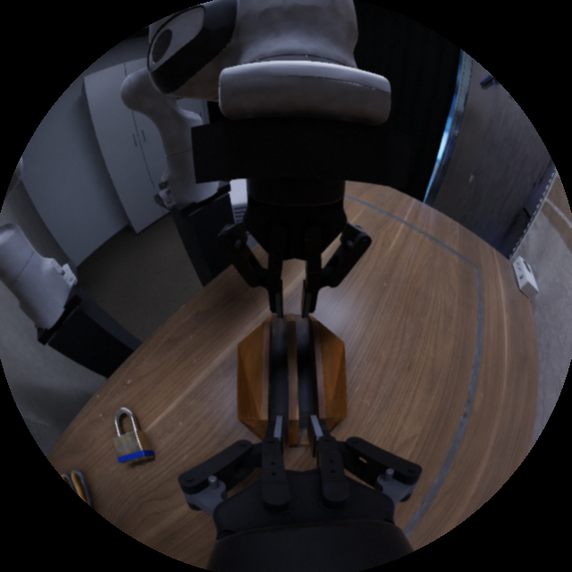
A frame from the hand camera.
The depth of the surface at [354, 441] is 0.102 m.
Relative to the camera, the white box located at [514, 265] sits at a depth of 0.365 m.
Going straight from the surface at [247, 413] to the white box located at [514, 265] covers 0.852 m.
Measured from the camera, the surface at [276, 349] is 0.247 m away.
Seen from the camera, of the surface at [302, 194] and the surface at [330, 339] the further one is the surface at [330, 339].
